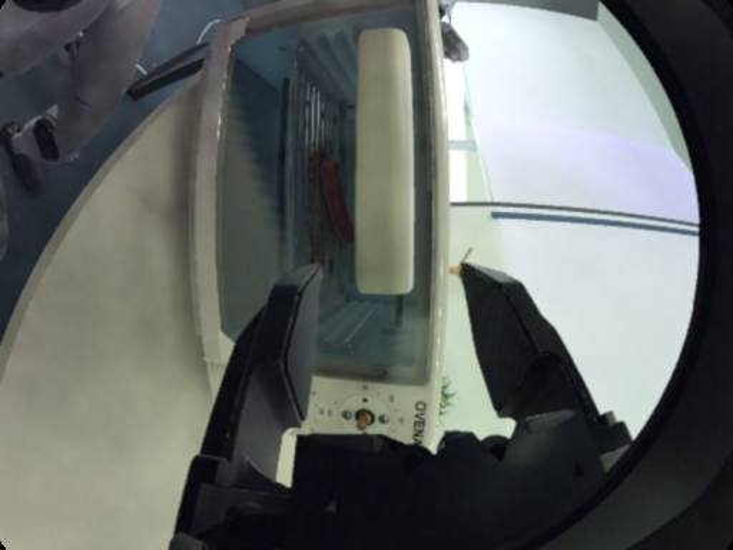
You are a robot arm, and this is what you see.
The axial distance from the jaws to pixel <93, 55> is 7.7 inches.
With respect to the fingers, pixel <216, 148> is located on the left.
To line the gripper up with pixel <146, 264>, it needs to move 5.9 inches left.
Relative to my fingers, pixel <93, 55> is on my left.
